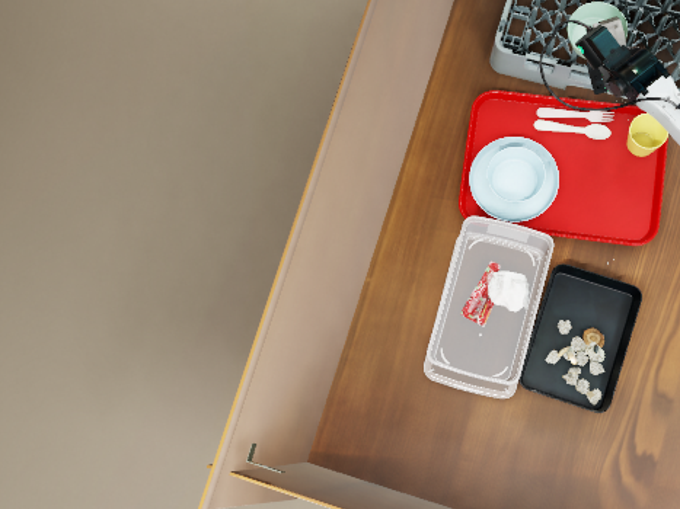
Prompt: need distance the black rectangular container near (609, 307) to the white crumpled napkin near (514, 298)
Measure in m. Number only.
Response: 0.20

Prompt: what depth is the clear plastic bin near (462, 345) at
Measure in m. Number only.
Response: 2.06

Prompt: Could you estimate how far the black rectangular container near (609, 307) is from the camera (m)? Number only.
Response: 2.06

Prompt: Does the red wrapper near (494, 266) lie beyond 1 meter of the camera? (yes/no)
Response: Yes

Prompt: Quick check: how far is the light blue bowl near (513, 170) from the red tray near (625, 207) (m)? Number only.
Response: 0.24

Prompt: Let me know whether the white crumpled napkin near (514, 298) is farther from the camera than 1 meter. (yes/no)
Response: Yes

Prompt: camera to the red tray near (625, 207) distance pls
Measure in m. Number only.
Response: 2.10

Prompt: Check if the light blue bowl near (513, 170) is closer to camera than the spot at (342, 92). (yes/no)
Response: No

